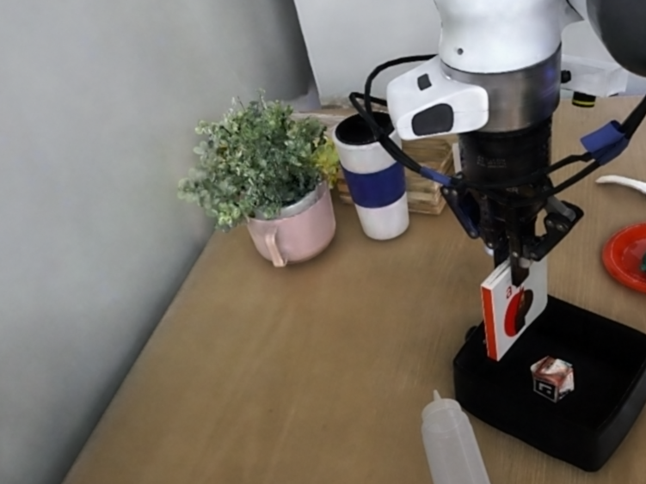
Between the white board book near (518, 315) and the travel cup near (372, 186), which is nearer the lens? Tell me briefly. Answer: The closer one is the white board book.
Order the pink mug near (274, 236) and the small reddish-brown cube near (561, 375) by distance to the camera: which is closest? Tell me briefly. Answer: the small reddish-brown cube
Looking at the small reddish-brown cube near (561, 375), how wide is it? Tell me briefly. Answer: About 4 centimetres.
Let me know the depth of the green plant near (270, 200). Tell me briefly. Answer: Maybe 87 centimetres.
